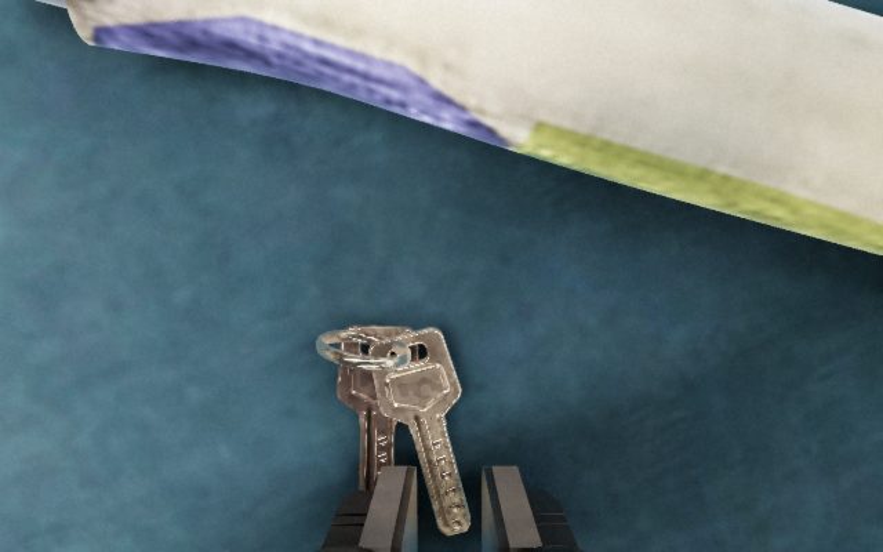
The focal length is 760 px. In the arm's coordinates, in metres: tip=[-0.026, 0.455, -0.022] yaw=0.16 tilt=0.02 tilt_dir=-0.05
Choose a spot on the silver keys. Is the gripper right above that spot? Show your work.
Silver keys: pixel (407, 378)
Going straight down, the gripper lands at: (448, 506)
Gap right in the picture ≈ -0.008 m
Gap up in the picture ≈ 0.027 m
Picture right, in the arm's axes = (cos(yaw), sin(yaw)) = (cos(0.16), sin(0.16)) = (0.987, 0.159)
Picture up, in the arm's axes = (-sin(yaw), cos(yaw)) = (-0.159, 0.987)
Move = gap right × picture right + gap up × picture up = -0.008 × (0.987, 0.159) + 0.027 × (-0.159, 0.987) = (-0.012, 0.025) m
Goal = tip + move = (-0.026, 0.455) + (-0.012, 0.025) = (-0.038, 0.480) m
Distance to move = √((-0.012)² + 0.025²) = 0.028 m
Lined up (within 0.02 m)? 0.028 ≥ 0.02, so no
